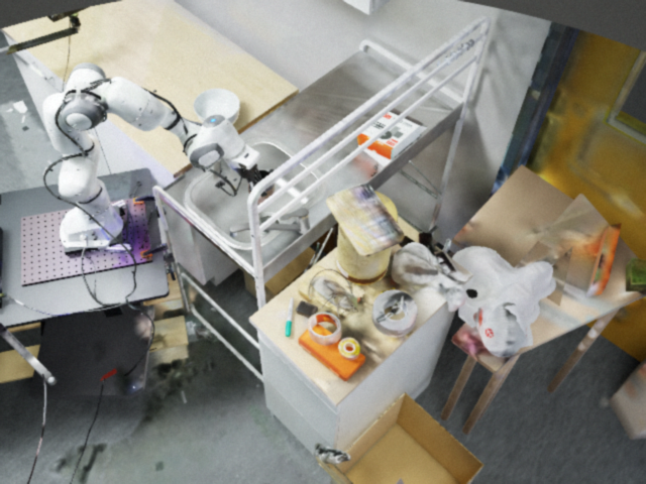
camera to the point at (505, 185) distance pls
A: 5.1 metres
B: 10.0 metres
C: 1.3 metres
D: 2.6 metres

D

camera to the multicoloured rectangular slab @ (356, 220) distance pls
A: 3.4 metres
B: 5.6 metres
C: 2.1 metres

C

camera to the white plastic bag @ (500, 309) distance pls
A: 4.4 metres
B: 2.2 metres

B

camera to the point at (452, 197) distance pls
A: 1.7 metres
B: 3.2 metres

B

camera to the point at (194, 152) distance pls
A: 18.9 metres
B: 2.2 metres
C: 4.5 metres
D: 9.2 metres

B

